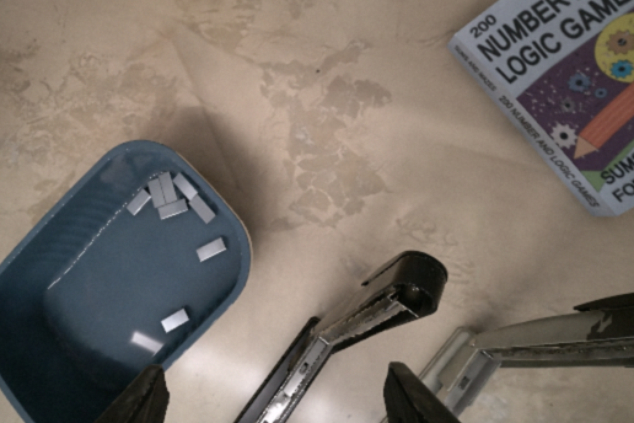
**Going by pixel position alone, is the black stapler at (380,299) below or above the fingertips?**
Above

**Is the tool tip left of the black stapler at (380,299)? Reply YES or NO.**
YES

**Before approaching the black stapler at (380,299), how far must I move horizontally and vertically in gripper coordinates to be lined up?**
61 millimeters to the right / 40 millimeters down

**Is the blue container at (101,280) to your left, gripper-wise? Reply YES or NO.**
YES

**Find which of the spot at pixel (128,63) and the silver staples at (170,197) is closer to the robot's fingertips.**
The silver staples at (170,197)

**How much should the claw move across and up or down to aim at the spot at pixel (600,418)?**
261 millimeters to the right / 176 millimeters down

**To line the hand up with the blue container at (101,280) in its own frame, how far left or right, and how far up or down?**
180 millimeters to the left / 120 millimeters down

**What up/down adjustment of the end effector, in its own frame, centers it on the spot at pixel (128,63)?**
87 millimeters up

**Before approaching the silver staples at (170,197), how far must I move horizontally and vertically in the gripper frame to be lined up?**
105 millimeters to the left / 36 millimeters down

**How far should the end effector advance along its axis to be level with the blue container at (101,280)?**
204 millimeters

